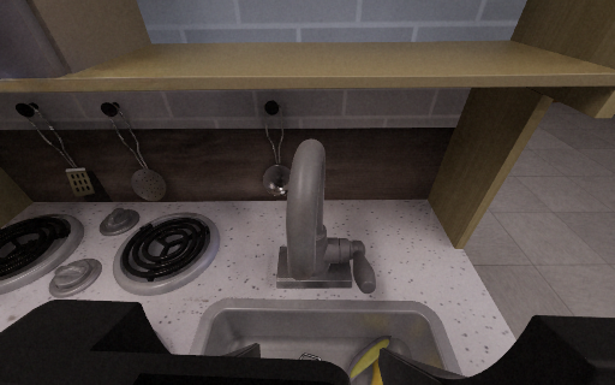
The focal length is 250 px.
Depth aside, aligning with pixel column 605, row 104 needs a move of 19 centimetres right and 13 centimetres up.
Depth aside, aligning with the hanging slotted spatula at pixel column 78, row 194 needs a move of 37 centimetres left and 0 centimetres up.
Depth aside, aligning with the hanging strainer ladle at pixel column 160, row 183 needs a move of 25 centimetres left and 2 centimetres up.
